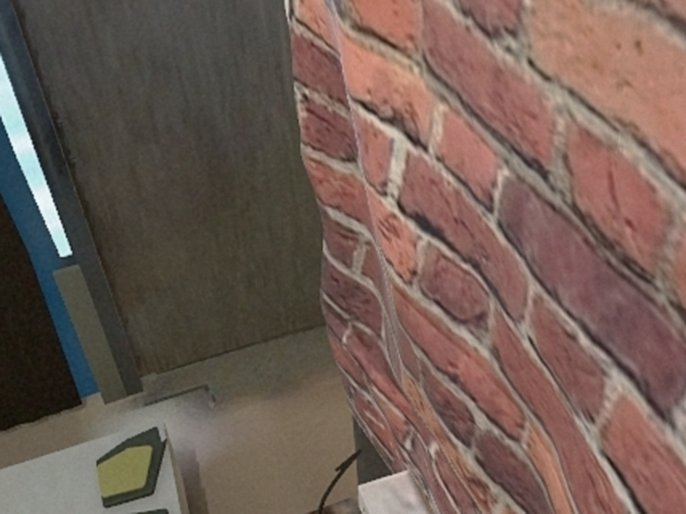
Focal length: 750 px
How far is the spot at pixel [69, 302] from me, looking through this camera, in metres? No need to be exact. Answer: 2.0 m
Depth reading at the spot at pixel [291, 23], in metres? No need to be exact. Answer: 0.8 m
distance camera the spot at pixel [103, 456]
Answer in metres. No need to be exact. Answer: 1.8 m
Depth reading at the spot at pixel [169, 455], in metres? No need to be exact. Answer: 1.8 m
Quick one: depth of the spot at pixel [550, 264], in metres? No need to be exact. Answer: 0.5 m
What distance is the spot at pixel [270, 477] from the camera at, in metres? No need to be exact. Answer: 2.0 m
Camera-to-spot at pixel [129, 84] range, in metres? No need to be exact. Answer: 1.8 m
Not the pixel distance, the real one: how far is the spot at pixel [129, 84] from the spot at pixel [550, 264], in metres? No need to be exact. Answer: 1.5 m
